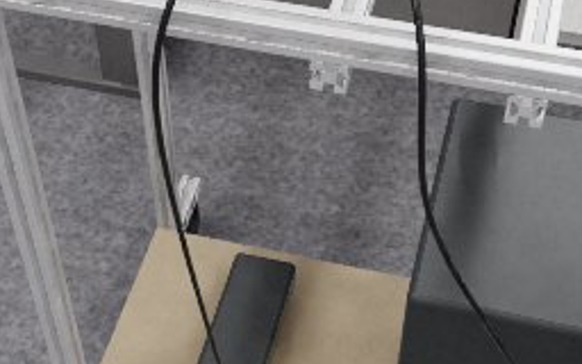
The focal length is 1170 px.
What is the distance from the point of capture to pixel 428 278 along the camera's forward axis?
0.821 metres

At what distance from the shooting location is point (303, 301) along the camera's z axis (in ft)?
3.701

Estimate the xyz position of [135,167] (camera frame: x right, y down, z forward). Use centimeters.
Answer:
(-18.1, -1.7, 136.1)

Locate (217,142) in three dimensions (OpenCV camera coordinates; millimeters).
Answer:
(-88, -47, 1387)

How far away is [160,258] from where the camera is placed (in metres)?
1.162

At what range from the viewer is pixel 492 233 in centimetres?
84.9

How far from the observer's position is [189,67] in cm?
147.2

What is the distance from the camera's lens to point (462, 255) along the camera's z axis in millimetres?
835

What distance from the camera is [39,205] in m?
0.812

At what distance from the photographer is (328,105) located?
142.8cm

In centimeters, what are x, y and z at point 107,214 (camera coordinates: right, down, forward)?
(-20.6, 3.7, 131.3)

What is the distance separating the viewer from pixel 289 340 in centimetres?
109.9
